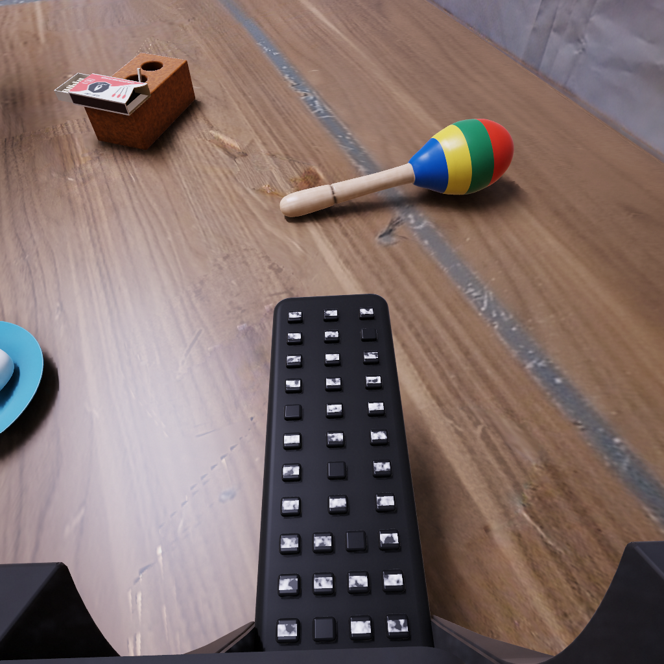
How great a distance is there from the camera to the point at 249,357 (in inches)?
11.52

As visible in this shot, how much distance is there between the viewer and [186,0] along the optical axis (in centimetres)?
64.1

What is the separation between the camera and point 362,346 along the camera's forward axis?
0.19 metres

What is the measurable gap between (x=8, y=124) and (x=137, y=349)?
1.065 ft

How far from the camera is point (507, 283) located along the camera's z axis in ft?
1.10

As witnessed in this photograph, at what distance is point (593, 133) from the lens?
455 mm

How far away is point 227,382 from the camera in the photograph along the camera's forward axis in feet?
0.92

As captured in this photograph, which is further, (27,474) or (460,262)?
(460,262)

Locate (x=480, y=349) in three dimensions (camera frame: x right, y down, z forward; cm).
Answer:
(9.6, 1.2, 29.9)

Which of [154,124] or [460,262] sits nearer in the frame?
[460,262]

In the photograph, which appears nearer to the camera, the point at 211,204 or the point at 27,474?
the point at 27,474

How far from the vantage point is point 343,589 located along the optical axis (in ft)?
0.45

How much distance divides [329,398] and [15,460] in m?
0.19

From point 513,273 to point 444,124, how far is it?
0.674 ft

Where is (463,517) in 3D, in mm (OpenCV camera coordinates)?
(68, 96, 237)

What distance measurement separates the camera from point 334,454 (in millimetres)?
162

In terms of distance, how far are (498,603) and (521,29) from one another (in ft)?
1.94
